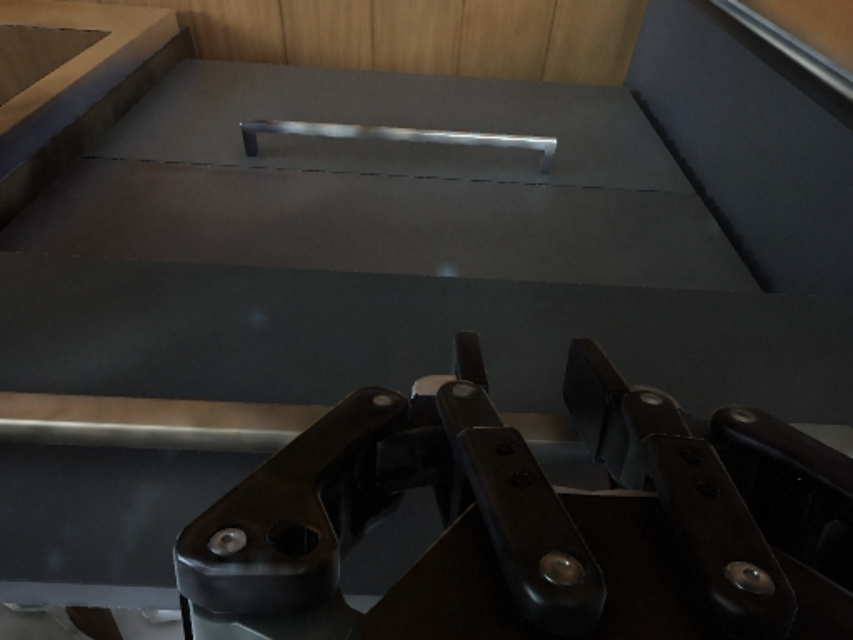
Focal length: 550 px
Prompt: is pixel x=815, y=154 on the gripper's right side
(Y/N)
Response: Y.

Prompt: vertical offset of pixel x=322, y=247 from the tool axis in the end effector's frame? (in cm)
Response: Down by 3.9 cm.

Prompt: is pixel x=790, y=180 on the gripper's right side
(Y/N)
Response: Y.

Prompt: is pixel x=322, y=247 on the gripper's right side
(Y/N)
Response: N.

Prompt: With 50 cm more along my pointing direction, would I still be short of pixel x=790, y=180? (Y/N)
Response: N.

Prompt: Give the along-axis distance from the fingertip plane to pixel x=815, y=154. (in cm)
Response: 30.5 cm.

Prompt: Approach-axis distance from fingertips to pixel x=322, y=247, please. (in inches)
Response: 12.4 in.

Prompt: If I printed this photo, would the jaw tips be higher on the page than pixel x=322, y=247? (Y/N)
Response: N.

